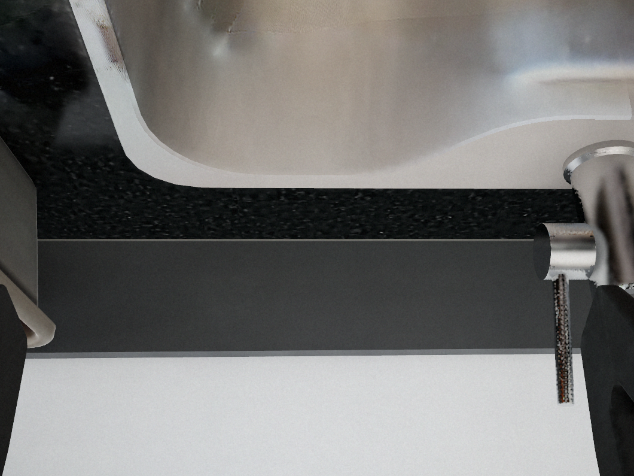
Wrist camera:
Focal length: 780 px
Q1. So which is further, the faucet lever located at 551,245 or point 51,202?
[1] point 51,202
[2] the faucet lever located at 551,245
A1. 1

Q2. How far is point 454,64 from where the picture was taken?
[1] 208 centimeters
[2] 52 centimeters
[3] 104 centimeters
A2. 2

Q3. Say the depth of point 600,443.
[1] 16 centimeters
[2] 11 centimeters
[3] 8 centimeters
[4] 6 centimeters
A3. 2

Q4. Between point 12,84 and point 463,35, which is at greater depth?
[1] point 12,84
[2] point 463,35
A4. 2

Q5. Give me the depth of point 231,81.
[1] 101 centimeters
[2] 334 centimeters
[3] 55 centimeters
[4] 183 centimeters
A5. 3

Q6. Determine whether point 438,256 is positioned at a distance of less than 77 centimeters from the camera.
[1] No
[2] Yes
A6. 2

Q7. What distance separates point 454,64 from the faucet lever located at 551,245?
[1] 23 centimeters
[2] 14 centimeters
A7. 2

